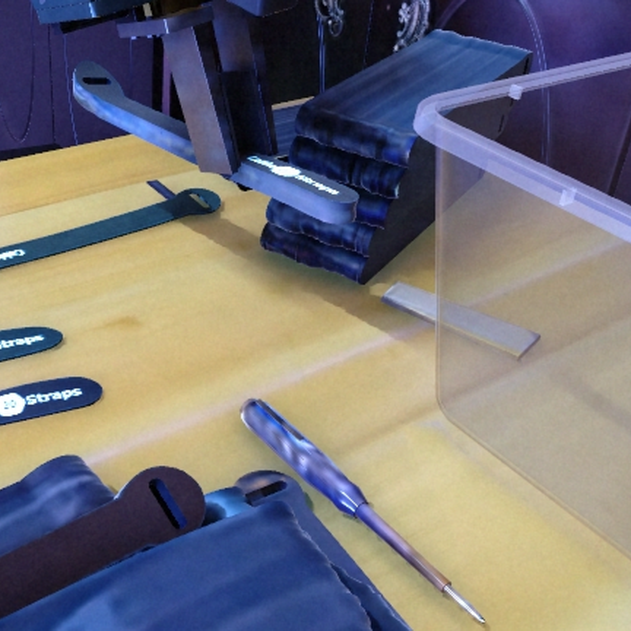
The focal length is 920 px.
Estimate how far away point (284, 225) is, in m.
0.52
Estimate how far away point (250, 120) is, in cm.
44.5
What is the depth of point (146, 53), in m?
1.19
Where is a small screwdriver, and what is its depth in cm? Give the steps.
Pixel: (323, 469)
Edge pixels: (243, 403), (484, 620)
Apparent size = sqrt((484 - 243)^2 + (620 - 403)^2) = 324 px
Actual size ≈ 13.5 cm
Distance from the camera = focal length * actual size / apparent size = 920 * 13.5 / 324 = 38.3 cm
